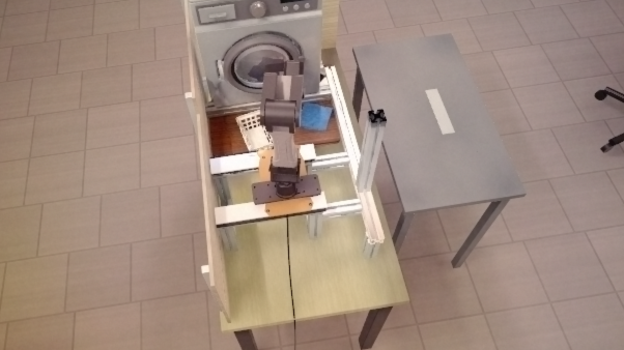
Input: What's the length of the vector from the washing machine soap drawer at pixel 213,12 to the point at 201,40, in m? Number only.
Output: 0.10
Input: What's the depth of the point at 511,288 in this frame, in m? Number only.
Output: 2.35
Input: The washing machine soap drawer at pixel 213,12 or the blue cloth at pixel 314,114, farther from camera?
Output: blue cloth
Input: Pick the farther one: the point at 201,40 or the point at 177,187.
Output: point at 177,187
